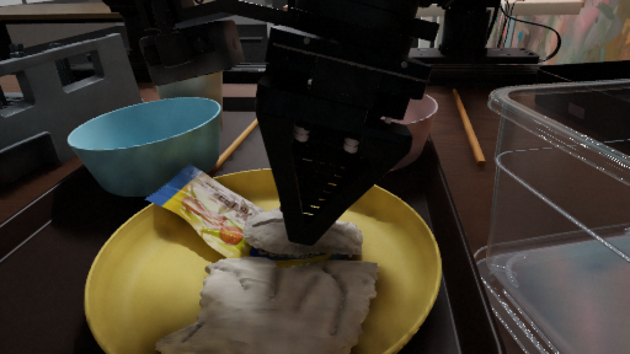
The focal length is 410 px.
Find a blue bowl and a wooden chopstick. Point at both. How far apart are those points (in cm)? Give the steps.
Blue bowl: at (144, 135), depth ≈ 38.3 cm
Wooden chopstick: at (471, 138), depth ≈ 40.3 cm
Offset in the image plane ≈ 31.8 cm
Depth offset = 40.3 - 38.3 = 2.0 cm
Total distance = √(offset in the image plane² + depth offset²) = √(31.8² + 2.0²) = 31.9 cm
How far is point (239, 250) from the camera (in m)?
0.24
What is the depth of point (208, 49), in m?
0.19
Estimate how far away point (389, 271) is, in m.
0.23
